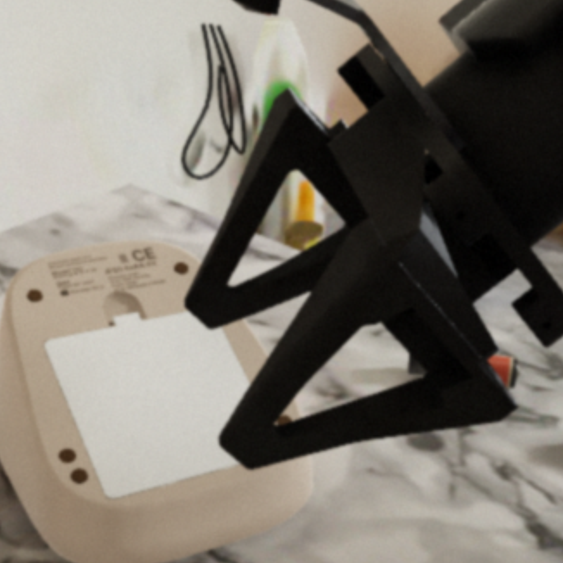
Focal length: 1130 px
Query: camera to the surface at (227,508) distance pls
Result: I'd estimate 0.398 m.
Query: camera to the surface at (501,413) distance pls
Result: I'd estimate 0.304 m.
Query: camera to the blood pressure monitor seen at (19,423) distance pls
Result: I'd estimate 0.411 m.
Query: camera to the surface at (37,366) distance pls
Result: I'd estimate 0.415 m.
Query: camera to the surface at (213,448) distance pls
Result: I'd estimate 0.405 m.
